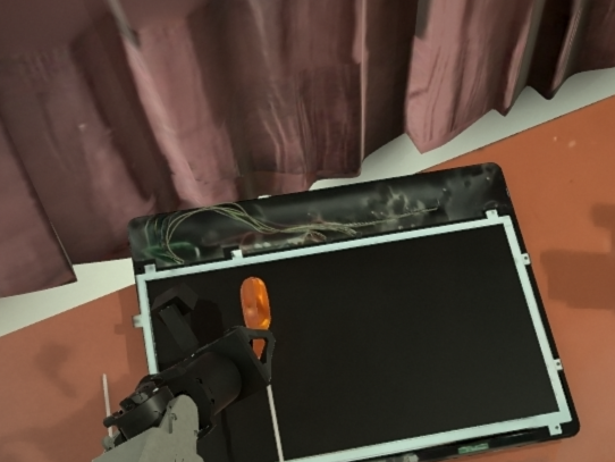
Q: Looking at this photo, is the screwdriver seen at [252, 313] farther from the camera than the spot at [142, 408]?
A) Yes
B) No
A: A
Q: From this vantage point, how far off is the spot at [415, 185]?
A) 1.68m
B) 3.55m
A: A
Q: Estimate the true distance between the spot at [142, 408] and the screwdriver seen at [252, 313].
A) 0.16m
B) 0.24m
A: B
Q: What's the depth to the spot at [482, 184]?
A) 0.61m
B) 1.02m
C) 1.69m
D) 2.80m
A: C
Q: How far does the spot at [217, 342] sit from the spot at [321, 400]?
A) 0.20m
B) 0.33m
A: A
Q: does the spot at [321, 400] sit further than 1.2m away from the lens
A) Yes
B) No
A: A
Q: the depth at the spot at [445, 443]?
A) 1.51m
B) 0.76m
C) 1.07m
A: A
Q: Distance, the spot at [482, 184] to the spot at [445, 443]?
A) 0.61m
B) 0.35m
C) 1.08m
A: B
